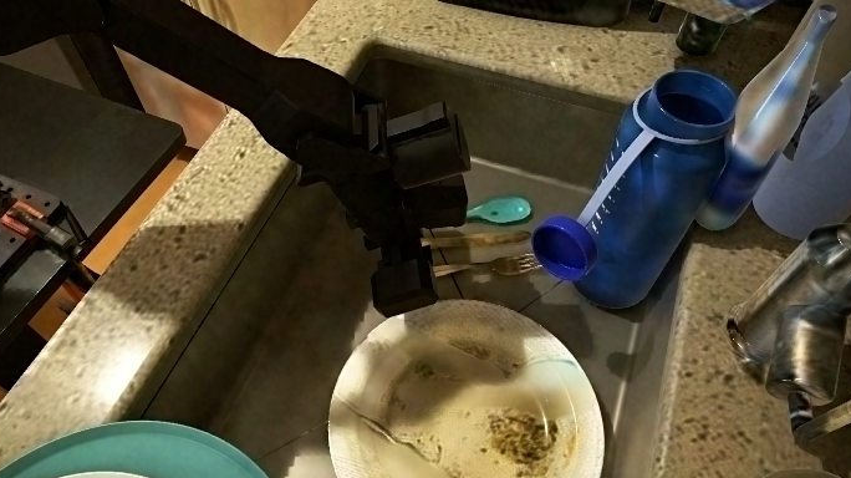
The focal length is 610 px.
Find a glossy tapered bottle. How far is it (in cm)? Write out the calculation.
Location: (775, 130)
Edge pixels: (701, 226), (834, 23)
Apparent size = sqrt((834 - 701)^2 + (226 - 23)^2) = 243 px
True size: about 18.5 cm
Depth = focal length * true size / apparent size = 610 * 18.5 / 243 = 46.4 cm
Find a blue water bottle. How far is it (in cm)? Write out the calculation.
Location: (655, 194)
Edge pixels: (603, 167), (697, 209)
Apparent size = sqrt((697 - 603)^2 + (209 - 167)^2) = 103 px
True size: about 9.0 cm
Depth = focal length * true size / apparent size = 610 * 9.0 / 103 = 53.3 cm
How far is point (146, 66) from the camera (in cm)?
149.9
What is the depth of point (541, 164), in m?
0.791
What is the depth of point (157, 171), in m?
0.703
